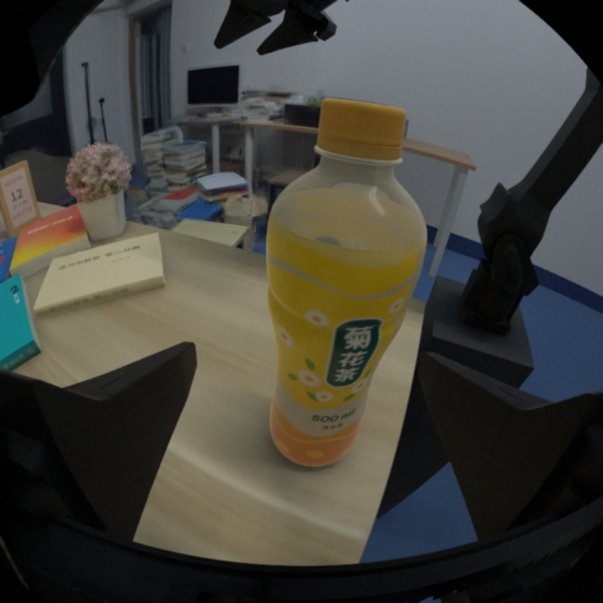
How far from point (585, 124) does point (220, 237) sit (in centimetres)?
103.8

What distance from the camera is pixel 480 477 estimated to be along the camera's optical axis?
0.07m

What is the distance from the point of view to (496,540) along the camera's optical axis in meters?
0.04

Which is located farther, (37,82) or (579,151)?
(579,151)

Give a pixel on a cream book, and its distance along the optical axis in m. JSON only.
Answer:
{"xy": [143, 268], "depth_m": 0.356}

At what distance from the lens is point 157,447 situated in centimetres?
7.7

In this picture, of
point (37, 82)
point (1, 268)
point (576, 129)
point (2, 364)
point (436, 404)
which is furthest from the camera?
point (1, 268)

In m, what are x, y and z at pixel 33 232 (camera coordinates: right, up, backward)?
(-0.527, 0.135, -0.429)

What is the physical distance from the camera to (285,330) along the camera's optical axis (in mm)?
122

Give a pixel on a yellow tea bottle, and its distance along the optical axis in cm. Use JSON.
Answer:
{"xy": [349, 251], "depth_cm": 9.1}

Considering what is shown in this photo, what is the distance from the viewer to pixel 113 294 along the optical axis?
328 millimetres

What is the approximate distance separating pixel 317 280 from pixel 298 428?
0.344 feet

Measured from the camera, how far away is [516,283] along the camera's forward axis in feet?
0.87

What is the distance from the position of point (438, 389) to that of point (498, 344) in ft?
0.95

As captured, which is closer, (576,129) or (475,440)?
(475,440)

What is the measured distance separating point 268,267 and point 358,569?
10.3 cm

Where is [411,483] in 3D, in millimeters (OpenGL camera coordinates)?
(231, -380, -534)

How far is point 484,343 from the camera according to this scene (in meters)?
0.31

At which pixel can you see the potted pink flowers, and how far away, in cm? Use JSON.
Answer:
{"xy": [94, 186], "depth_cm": 37.0}

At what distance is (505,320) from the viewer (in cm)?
32.3
